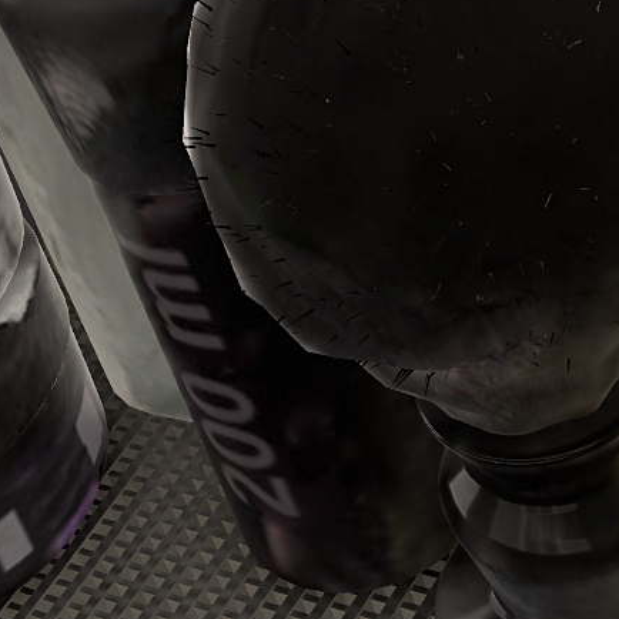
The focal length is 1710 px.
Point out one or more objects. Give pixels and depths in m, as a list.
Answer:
- black neck duster (427, 116): 0.185 m

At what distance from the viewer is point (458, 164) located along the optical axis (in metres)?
0.184

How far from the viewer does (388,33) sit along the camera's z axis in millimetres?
188

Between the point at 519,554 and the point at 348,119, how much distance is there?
0.094m

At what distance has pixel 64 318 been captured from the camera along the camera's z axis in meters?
0.347

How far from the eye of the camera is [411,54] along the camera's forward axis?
186 mm

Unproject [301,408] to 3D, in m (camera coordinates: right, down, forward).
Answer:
(-0.001, 0.017, 0.288)

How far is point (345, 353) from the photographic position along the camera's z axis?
20.8 centimetres

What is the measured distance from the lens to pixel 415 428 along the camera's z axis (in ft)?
0.987

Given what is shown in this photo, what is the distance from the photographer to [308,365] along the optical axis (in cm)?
28.2

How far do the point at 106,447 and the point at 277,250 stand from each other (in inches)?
6.77

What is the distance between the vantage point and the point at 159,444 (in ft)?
1.206

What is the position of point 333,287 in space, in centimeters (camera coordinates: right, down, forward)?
(0.3, -0.3, 19.6)
